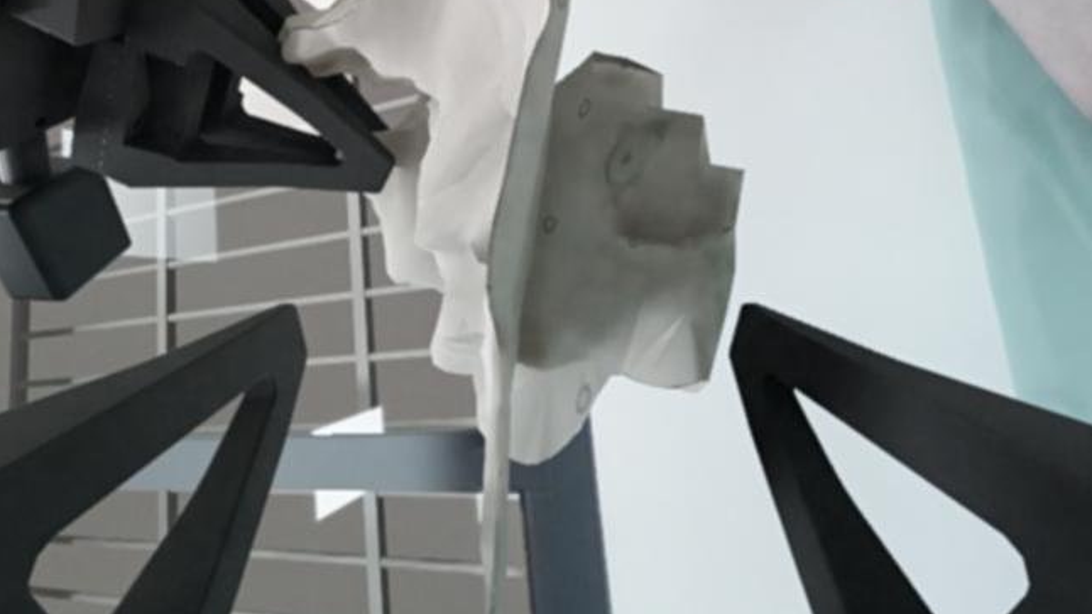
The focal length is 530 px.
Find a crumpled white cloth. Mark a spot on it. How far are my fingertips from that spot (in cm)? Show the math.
Where the fingertips would meet: at (518, 328), depth ≈ 11.0 cm
Crumpled white cloth: at (528, 264), depth ≈ 16.3 cm
Ahead = object depth - fingertip depth = 16.3 - 11.0 = 5.3 cm
Right of the fingertips ≈ 0.4 cm
Down from the fingertips ≈ -1.2 cm
Distance = √(ahead² + right² + down²) = √(5.3² + 0.4² + (-1.2)²) = 5.4 cm
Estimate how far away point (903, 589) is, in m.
0.08
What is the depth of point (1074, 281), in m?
0.34
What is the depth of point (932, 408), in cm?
6.0
